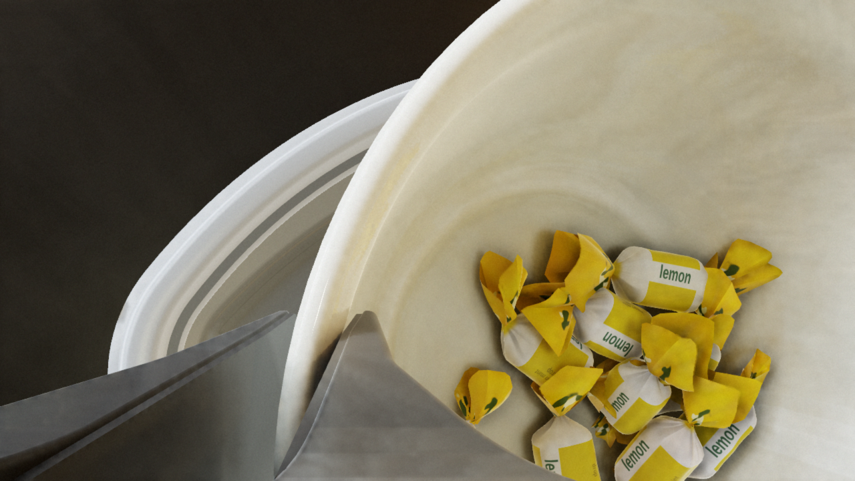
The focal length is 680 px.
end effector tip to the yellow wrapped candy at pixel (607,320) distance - 3.3 in
